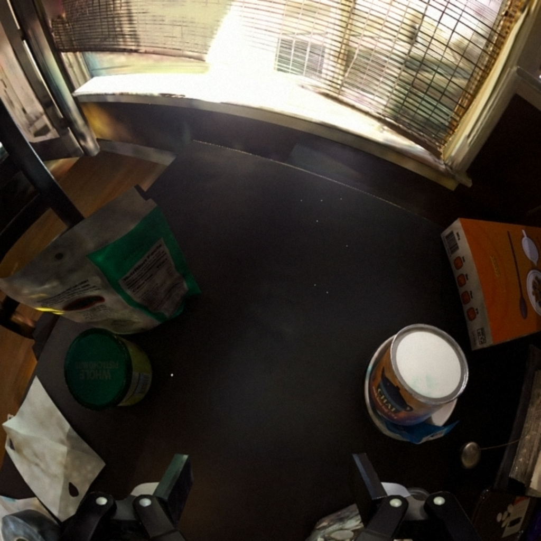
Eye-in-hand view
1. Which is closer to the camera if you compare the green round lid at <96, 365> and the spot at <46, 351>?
The green round lid at <96, 365>, by the look of it.
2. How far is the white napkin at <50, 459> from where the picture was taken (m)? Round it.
The depth is 0.21 m.
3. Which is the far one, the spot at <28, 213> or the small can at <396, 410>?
It would be the spot at <28, 213>.
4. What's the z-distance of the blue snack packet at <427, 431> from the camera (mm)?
It's about 198 mm away.
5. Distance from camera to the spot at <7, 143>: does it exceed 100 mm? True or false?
true
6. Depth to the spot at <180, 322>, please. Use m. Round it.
The spot at <180, 322> sits about 0.31 m away.
